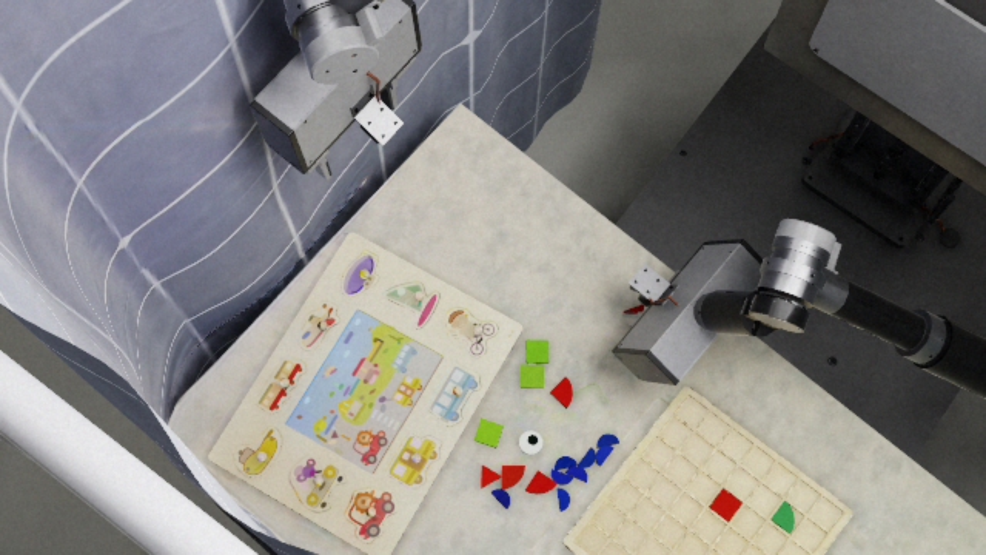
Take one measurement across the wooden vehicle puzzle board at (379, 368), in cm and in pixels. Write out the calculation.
Real span ~ 29.2 cm
Endpoints: (295, 511), (434, 277)
Span in the image = sqrt((434 - 295)**2 + (511 - 277)**2) = 272 px
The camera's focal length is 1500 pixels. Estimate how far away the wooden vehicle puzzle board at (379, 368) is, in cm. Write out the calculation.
Depth = focal length * real span / span in the image = 1500 * 29.2 / 272 = 161.0 cm
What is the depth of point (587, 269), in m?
1.647
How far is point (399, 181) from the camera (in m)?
1.676
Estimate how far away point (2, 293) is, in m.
0.601
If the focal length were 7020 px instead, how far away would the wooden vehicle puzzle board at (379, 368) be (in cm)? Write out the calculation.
Depth = focal length * real span / span in the image = 7020 * 29.2 / 272 = 753.6 cm
